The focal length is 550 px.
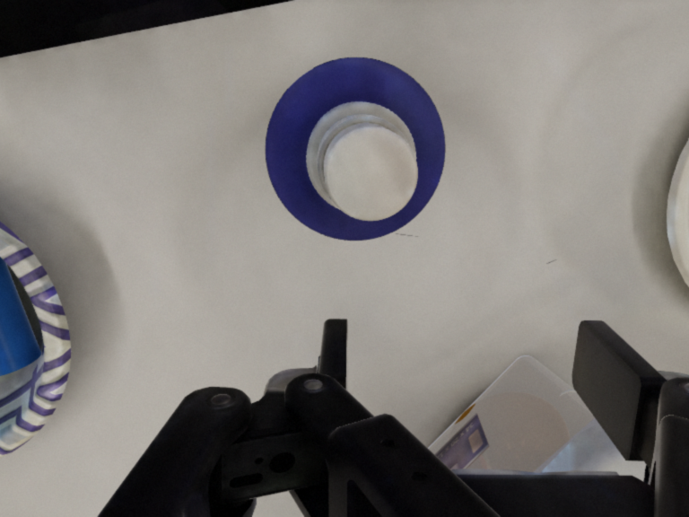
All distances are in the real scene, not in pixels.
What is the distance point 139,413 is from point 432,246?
19.5 cm

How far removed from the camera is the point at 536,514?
84 mm

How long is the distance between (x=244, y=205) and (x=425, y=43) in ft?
0.407

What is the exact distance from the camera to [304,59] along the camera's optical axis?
0.276m

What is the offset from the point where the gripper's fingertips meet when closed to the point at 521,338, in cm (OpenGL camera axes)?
(6.9, -2.3, -15.1)

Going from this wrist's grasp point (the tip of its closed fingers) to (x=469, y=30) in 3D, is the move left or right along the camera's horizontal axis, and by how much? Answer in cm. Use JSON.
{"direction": "right", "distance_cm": 2.8}

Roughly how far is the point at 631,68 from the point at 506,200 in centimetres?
9.1

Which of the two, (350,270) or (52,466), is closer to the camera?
(350,270)

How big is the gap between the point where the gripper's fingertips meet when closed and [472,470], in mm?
75

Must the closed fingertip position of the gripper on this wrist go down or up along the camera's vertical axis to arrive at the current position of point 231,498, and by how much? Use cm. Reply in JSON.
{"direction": "down", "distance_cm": 2.5}

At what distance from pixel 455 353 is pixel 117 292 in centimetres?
19.4

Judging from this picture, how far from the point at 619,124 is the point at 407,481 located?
0.883 feet

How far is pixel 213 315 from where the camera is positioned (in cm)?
30.9

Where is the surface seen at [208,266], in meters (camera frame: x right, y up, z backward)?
(-0.074, -0.004, -0.302)

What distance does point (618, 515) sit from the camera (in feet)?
0.277

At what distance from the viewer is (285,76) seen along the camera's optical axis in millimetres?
278

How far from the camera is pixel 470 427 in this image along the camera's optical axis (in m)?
0.302

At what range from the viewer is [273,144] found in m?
0.152

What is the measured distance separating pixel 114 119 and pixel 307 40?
0.105m

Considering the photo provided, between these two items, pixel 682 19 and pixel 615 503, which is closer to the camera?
pixel 615 503

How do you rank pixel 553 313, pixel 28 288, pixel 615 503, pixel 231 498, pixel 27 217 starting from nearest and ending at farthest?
pixel 615 503 → pixel 231 498 → pixel 28 288 → pixel 27 217 → pixel 553 313

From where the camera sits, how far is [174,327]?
1.018ft

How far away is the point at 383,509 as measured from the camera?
0.267ft

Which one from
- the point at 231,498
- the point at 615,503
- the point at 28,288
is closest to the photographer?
the point at 615,503

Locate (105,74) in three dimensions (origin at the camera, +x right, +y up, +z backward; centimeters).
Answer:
(-11.8, 9.1, -27.4)

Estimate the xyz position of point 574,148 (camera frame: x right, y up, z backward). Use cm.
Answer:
(12.2, 5.8, -29.2)

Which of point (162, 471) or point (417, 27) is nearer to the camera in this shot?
point (162, 471)
